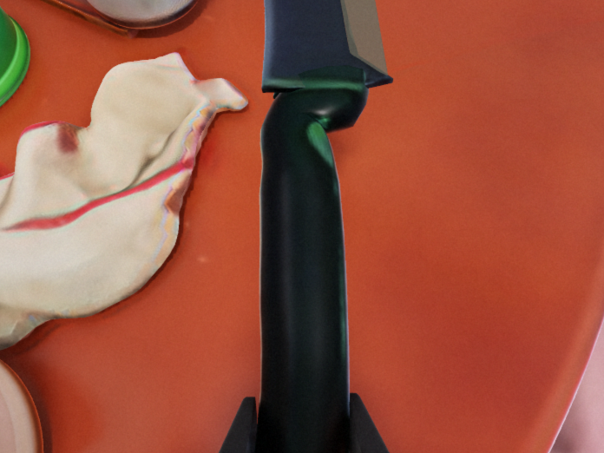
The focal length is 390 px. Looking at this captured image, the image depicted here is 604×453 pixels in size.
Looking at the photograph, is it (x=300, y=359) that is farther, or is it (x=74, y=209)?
(x=74, y=209)

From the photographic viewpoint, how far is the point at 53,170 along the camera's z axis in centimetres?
20.1

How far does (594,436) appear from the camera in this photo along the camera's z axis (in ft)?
1.510

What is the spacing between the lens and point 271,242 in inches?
5.03

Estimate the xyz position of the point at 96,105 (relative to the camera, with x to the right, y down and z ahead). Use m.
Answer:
(-0.119, -0.070, 0.223)

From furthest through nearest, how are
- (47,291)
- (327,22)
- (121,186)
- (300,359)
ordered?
(121,186)
(47,291)
(327,22)
(300,359)

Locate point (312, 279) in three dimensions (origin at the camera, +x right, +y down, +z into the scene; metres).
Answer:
(0.003, 0.016, 0.117)

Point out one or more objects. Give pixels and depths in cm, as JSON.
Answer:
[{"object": "beige tea towel", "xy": [89, 213], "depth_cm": 19.7}, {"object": "black knife", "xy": [307, 390], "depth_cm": 10.5}]

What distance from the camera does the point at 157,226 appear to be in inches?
8.11

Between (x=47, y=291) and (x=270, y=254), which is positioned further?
(x=47, y=291)

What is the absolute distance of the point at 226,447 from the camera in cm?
9.4

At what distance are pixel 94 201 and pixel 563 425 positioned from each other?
0.572 meters

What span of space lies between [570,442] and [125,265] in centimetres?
55.8

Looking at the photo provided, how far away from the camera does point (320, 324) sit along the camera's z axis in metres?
0.112

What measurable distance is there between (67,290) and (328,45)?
0.551 feet

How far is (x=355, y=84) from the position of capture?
146 mm

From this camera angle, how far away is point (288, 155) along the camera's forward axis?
5.28 inches

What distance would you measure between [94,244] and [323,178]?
13.0 cm
